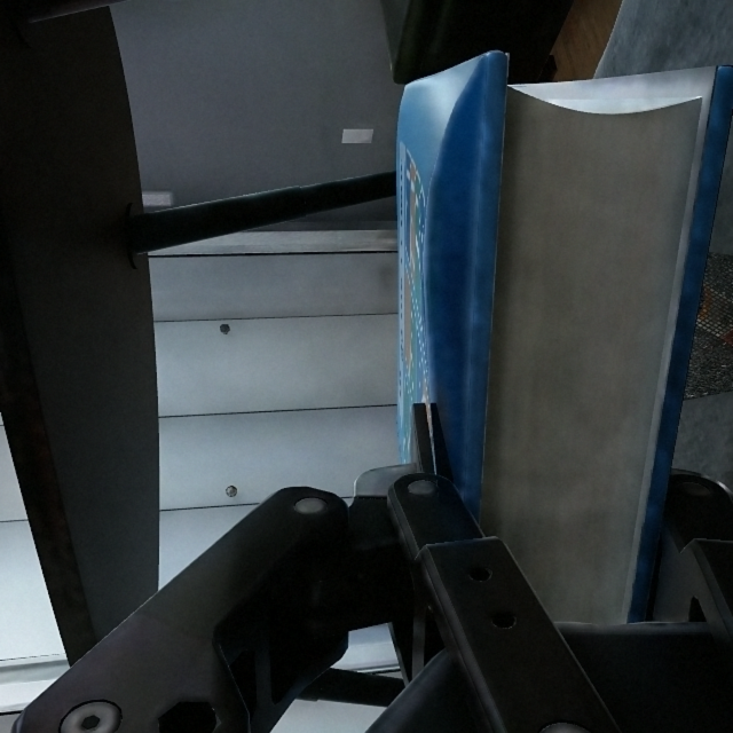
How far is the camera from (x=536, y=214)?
0.10 metres

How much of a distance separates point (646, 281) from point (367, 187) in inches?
25.35

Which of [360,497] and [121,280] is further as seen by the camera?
[121,280]

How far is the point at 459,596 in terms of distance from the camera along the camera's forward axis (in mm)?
88

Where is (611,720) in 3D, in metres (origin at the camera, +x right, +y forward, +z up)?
(0.023, 0.070, -0.033)

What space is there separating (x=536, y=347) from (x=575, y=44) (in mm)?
2025

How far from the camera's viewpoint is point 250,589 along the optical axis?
97 millimetres

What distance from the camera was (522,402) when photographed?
0.11m

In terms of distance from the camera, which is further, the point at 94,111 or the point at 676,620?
the point at 94,111

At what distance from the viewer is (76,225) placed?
50.9cm

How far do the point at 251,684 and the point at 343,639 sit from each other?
0.077ft

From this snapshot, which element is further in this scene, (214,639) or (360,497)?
(360,497)

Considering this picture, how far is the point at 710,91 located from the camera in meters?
0.10

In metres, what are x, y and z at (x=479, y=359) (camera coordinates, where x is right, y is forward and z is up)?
(0.016, 0.108, 0.001)

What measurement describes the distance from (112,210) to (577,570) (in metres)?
0.57

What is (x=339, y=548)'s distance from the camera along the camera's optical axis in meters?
0.12

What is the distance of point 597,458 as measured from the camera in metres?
0.12
